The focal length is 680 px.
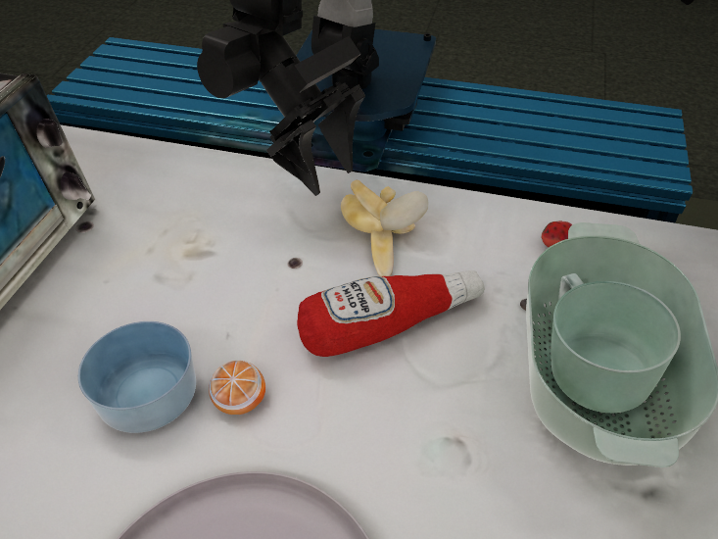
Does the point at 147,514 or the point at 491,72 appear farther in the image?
the point at 491,72

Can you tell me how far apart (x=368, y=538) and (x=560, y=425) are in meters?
0.21

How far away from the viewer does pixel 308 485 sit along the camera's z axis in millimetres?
664

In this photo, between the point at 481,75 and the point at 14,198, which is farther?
the point at 481,75

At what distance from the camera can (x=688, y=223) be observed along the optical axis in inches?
69.89

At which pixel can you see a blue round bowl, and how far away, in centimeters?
[142,367], 78.5 centimeters

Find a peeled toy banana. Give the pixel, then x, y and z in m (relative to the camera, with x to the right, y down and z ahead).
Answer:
(395, 213), at (0.047, -0.073, 0.882)

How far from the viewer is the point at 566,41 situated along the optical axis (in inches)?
97.26

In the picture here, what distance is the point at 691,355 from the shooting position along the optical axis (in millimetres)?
703

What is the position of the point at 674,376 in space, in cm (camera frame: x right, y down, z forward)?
(34.0, 11.6, 72.1)

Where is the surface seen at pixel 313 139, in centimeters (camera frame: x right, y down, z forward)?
(-7.0, -20.3, 106.6)

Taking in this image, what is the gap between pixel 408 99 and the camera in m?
1.01

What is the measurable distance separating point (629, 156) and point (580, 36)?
1.66m

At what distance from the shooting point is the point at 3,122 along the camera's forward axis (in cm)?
79.5

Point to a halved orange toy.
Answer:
(240, 382)

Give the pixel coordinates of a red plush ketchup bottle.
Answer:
(396, 304)

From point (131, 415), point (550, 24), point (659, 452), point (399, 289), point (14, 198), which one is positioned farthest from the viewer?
point (550, 24)

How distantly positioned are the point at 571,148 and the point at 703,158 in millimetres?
1149

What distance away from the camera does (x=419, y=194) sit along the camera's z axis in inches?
34.72

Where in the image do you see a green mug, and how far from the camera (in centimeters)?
[618,323], 76.7 centimeters

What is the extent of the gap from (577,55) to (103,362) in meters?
2.14

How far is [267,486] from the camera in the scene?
679mm
